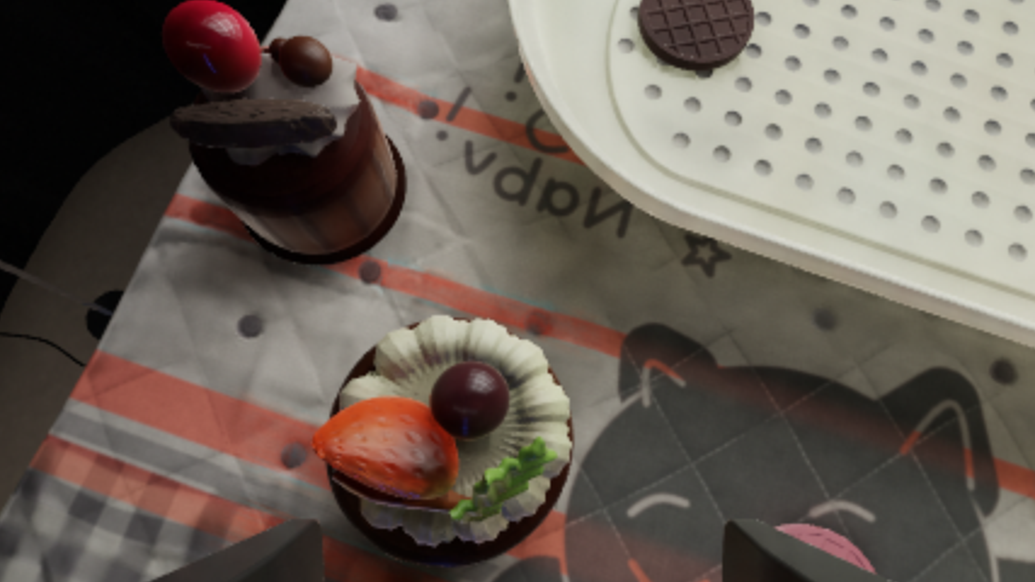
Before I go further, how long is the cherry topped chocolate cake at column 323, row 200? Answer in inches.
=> I'd guess 3.4 inches.
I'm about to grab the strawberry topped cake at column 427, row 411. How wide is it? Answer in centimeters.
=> The strawberry topped cake at column 427, row 411: about 6.1 centimeters.
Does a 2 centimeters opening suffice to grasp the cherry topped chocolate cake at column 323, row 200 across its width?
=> no
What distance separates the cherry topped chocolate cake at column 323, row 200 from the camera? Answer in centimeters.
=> Close to 16.8 centimeters.
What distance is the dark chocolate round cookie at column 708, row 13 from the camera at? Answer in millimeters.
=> 220 millimeters from the camera.
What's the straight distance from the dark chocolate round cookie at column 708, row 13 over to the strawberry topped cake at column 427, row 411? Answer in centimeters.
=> Estimated: 19.0 centimeters.
